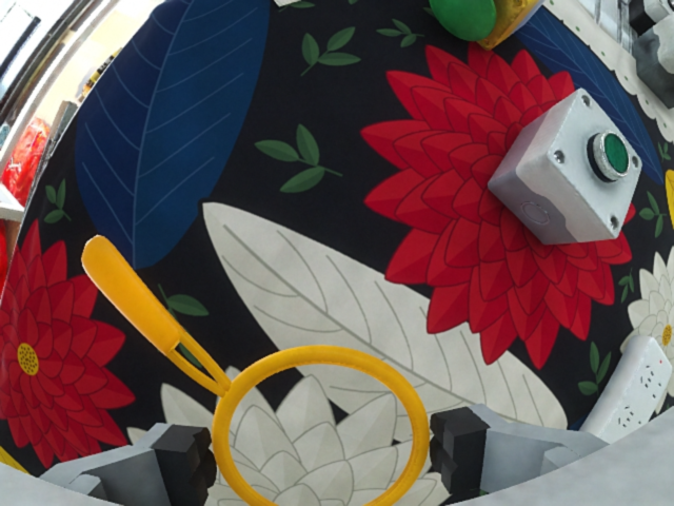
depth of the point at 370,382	21 centimeters
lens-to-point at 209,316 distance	20 centimeters
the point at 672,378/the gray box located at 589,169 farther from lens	the point at 672,378
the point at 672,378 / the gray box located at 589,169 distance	33 centimeters
